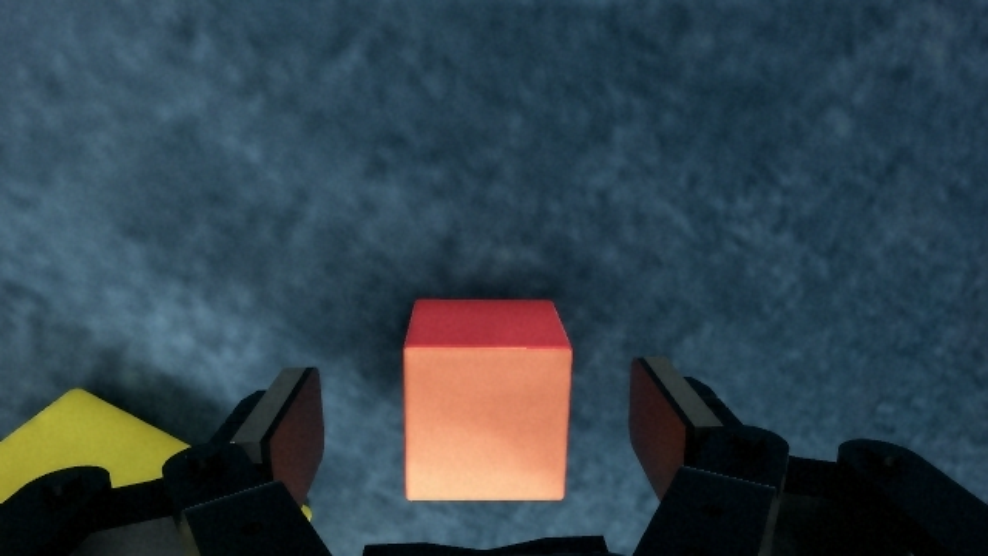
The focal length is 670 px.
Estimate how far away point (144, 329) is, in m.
0.175
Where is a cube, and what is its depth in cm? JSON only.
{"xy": [494, 437], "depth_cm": 14.8}
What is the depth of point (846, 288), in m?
0.179
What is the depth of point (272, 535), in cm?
7.7
